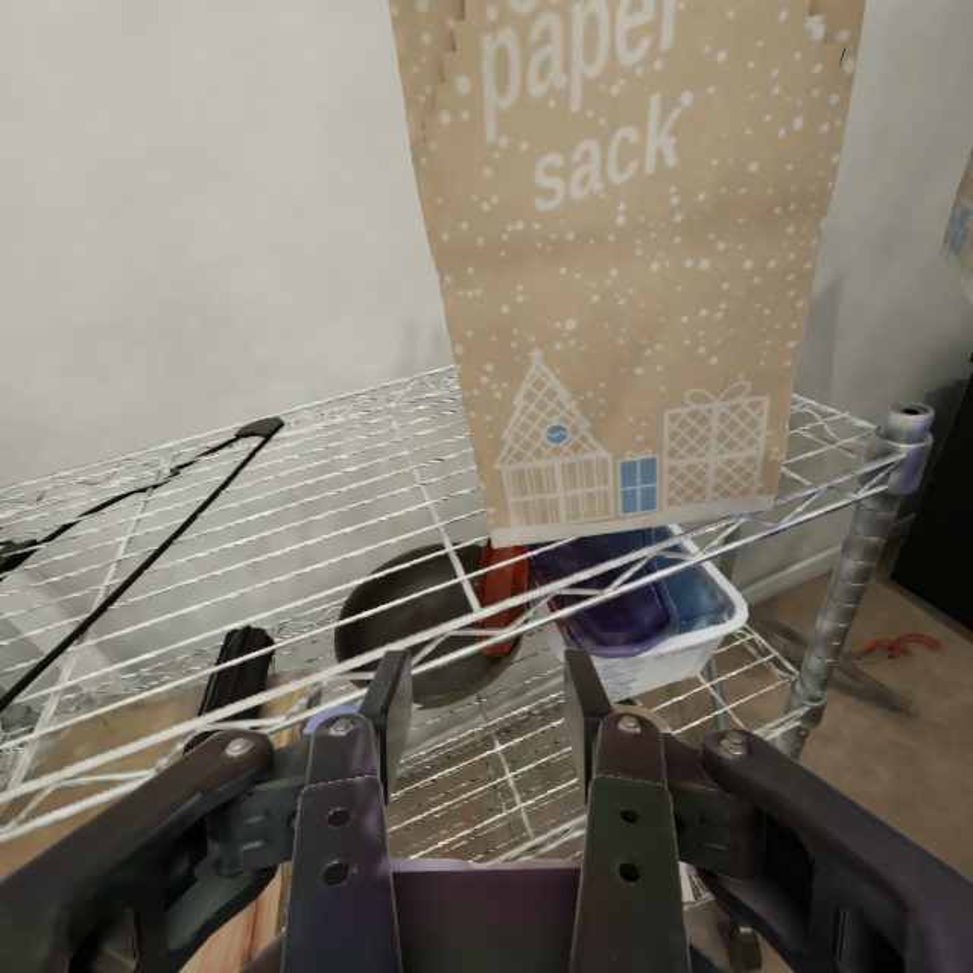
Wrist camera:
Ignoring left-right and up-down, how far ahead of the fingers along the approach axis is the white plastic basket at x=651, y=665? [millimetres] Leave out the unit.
335
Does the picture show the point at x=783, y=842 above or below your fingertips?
below
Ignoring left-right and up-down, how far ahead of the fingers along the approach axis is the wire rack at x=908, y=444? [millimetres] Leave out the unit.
194
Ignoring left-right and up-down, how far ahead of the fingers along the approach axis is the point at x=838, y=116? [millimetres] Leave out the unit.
63
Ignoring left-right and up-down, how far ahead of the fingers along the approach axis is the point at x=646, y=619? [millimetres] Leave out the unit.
310
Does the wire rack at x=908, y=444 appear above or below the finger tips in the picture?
above
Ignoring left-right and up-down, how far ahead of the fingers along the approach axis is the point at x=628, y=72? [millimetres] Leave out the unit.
66
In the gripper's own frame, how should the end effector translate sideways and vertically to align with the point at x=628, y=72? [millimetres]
right: 56, then up: 214
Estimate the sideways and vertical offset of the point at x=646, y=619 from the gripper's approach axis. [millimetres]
right: 152, then down: 99
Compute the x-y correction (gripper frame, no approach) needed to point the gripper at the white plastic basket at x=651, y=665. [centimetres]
right: 16.7, then down: 15.5
